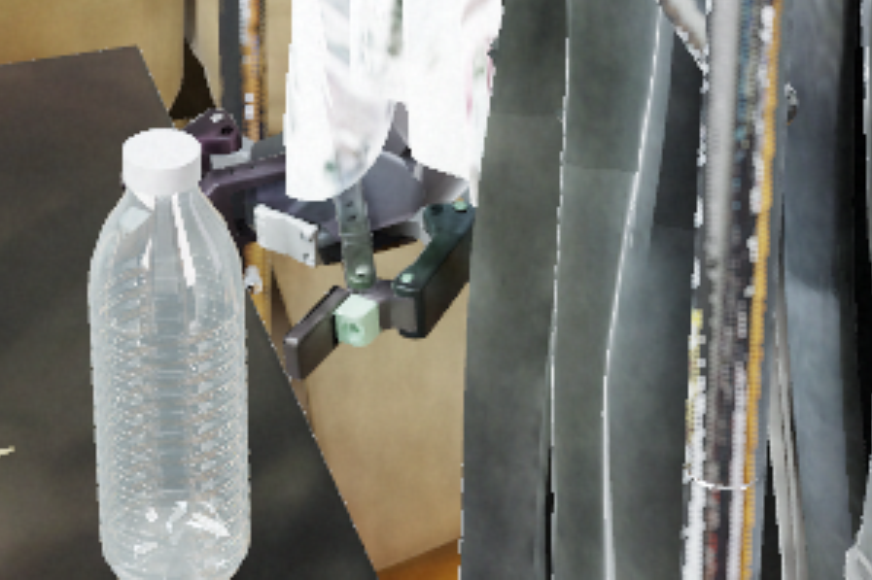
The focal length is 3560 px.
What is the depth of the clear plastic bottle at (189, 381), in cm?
139.1
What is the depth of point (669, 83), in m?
1.13
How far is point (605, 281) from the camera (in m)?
1.23
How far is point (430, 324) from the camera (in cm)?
142.3
